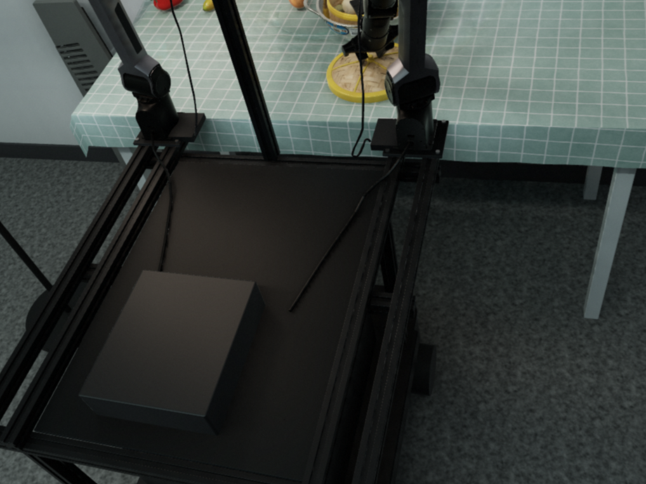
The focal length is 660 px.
Determine whether the spot at column 179, row 101 is positioned at a distance of less than 0.8 metres from the camera. Format: JSON
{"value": false}
Which one is closer up, the spot at column 320, row 143 or the spot at column 308, row 333? Format: JSON
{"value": "spot at column 308, row 333"}
What's the distance from my viewpoint to the spot at column 75, row 418 in meters? Format: JSON
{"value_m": 1.12}
Out of the spot at column 421, row 260 and the spot at column 625, row 10, which one is the farther away? Format: JSON
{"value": "spot at column 421, row 260"}
What's the depth to the spot at column 537, row 279 in meters? Format: JSON
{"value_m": 2.01}
What is the true 3D distance from the spot at column 179, row 101 to the spot at column 308, row 333 in meters? Format: JSON
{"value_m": 0.79}
